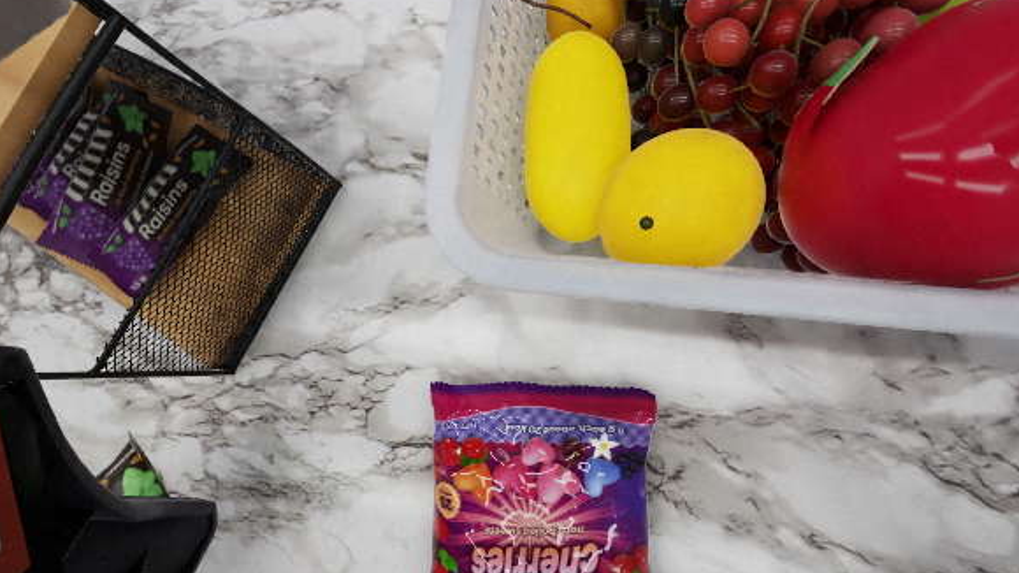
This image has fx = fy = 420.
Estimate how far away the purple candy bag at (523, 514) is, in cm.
23.6
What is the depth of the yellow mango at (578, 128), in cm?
22.2
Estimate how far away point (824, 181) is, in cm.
15.9
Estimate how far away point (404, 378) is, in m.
0.28
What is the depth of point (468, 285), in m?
0.28
